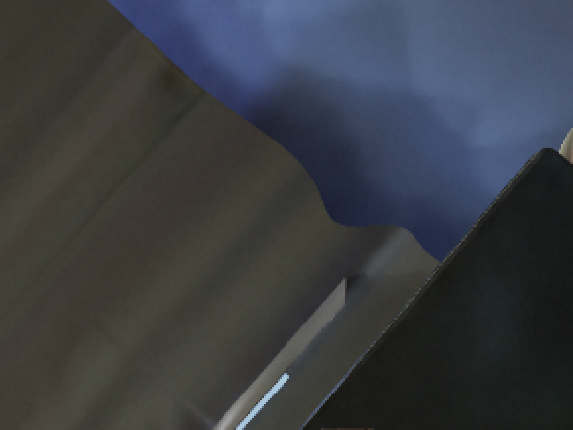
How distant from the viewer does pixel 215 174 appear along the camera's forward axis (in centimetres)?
154.3

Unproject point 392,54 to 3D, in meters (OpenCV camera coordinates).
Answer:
(0.133, -0.201, 1.604)

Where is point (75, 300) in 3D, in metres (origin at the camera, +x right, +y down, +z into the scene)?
(-0.254, 0.103, 1.567)

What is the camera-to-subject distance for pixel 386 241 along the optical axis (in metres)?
1.499

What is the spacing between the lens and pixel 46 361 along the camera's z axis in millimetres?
1549

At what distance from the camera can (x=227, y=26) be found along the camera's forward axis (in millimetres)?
1664

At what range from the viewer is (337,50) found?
1.622 m

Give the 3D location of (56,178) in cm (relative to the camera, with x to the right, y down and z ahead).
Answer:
(-28.6, -4.5, 161.0)

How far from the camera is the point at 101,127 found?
161.0 centimetres

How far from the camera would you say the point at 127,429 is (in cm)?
150.4

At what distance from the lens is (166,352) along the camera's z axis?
1.507 m

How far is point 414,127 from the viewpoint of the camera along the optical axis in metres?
1.579
